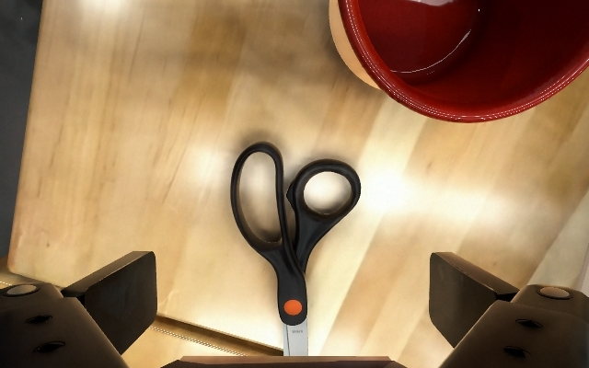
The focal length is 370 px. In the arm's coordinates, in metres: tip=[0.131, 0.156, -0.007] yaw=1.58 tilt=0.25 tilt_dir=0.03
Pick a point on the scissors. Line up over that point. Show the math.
Scissors: pixel (294, 272)
Spot straight below the gripper: (291, 194)
Gap right in the picture ≈ 0.001 m
Gap up in the picture ≈ -0.044 m
Picture right, in the arm's axes = (cos(yaw), sin(yaw)) = (cos(1.58), sin(1.58)) = (-0.009, 1.000)
Picture up, in the arm's axes = (-sin(yaw), cos(yaw)) = (-1.000, -0.009)
Move = gap right × picture right + gap up × picture up = 0.001 × (-0.009, 1.000) + (-0.044) × (-1.000, -0.009) = (0.044, 0.001) m
New position = tip + move = (0.131, 0.156) + (0.044, 0.001) = (0.175, 0.157) m
Distance to move = √(0.044² + 0.001²) = 0.044 m
Lined up already (within 0.02 m)? 0.044 ≥ 0.02, so no
